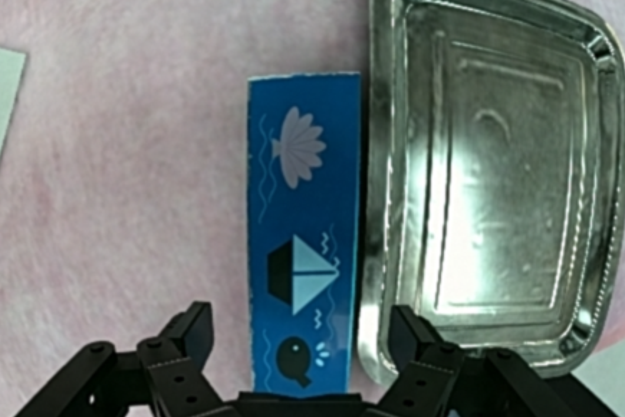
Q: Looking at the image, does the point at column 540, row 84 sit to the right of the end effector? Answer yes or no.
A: yes
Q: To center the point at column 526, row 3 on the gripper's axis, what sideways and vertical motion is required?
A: 13.6 cm right, 17.7 cm up
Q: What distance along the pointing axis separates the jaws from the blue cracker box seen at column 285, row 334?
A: 0.6 cm
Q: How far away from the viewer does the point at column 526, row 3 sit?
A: 14.7 cm
